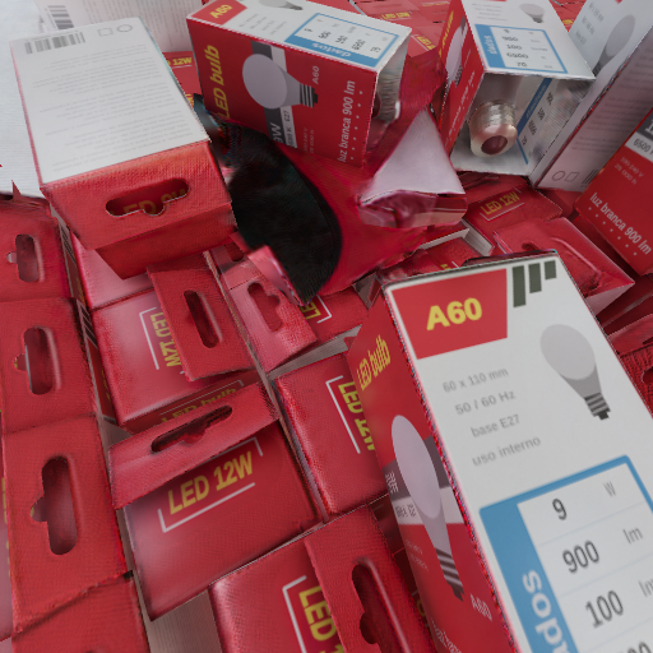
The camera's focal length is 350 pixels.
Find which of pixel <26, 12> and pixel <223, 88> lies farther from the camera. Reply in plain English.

Of pixel <26, 12> and pixel <223, 88>, the more remote from the camera is pixel <26, 12>.

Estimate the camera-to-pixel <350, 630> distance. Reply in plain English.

In camera coordinates, pixel <350, 630> has a depth of 98 millimeters.

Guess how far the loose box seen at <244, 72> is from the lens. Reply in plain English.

The loose box seen at <244, 72> has a depth from the camera of 190 millimeters.

